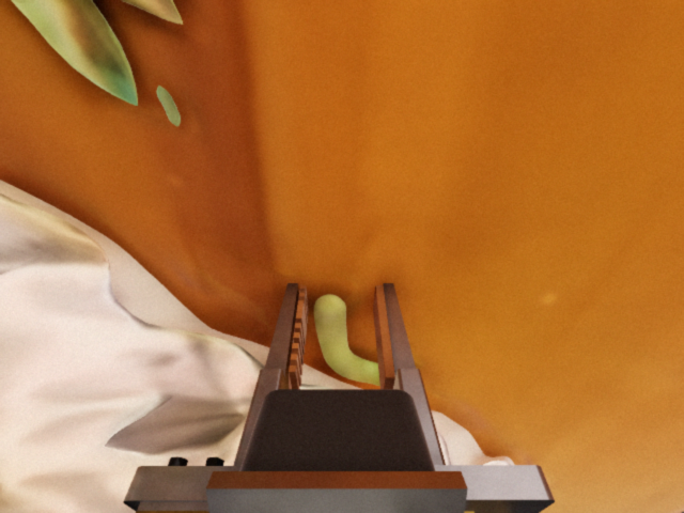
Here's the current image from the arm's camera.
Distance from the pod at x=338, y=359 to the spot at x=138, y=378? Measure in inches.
3 in
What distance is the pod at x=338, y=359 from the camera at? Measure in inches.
6 in
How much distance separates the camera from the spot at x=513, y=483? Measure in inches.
3 in
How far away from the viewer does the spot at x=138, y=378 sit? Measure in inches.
5 in
